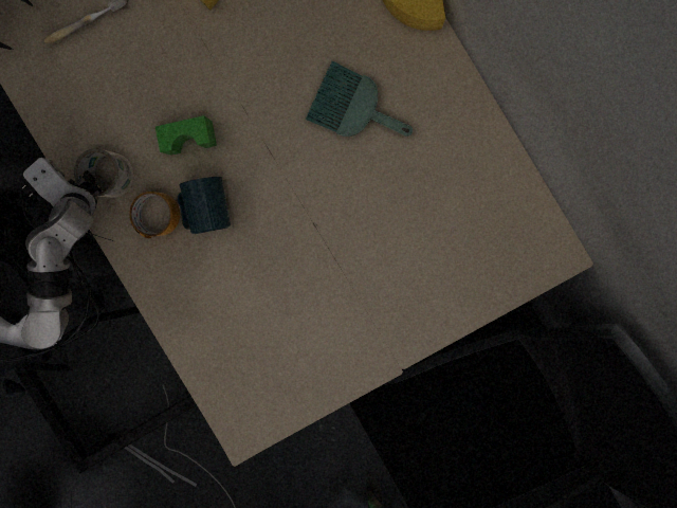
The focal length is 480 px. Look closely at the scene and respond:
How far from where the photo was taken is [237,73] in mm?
926

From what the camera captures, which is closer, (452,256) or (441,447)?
(452,256)

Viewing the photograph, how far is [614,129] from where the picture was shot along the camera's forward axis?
608 millimetres

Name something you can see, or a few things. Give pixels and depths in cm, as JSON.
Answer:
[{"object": "mug", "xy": [208, 200], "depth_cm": 87.3}, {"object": "clear tape roll", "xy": [125, 169], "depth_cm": 92.2}, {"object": "green block", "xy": [172, 143], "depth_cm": 89.7}, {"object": "small teal brush", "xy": [362, 106], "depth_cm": 90.6}, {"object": "yellow tape roll", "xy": [134, 205], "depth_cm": 92.3}, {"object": "toothbrush", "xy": [55, 36], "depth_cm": 92.9}]

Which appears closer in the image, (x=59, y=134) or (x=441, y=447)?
(x=59, y=134)

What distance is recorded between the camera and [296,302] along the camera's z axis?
95.3cm

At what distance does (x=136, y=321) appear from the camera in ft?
5.891

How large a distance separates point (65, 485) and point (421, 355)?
171.6 cm

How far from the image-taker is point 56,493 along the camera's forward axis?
1872mm

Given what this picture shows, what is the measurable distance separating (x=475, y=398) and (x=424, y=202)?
1.942ft

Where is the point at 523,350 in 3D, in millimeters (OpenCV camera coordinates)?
(458, 241, 1226)

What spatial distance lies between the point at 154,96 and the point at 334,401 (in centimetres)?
70.4

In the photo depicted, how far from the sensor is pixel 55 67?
0.947 meters

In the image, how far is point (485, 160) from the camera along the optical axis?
35.82 inches

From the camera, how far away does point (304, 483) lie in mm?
1802

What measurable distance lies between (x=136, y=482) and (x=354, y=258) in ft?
4.947

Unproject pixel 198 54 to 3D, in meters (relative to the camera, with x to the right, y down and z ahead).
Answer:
(-0.274, -0.389, 0.927)
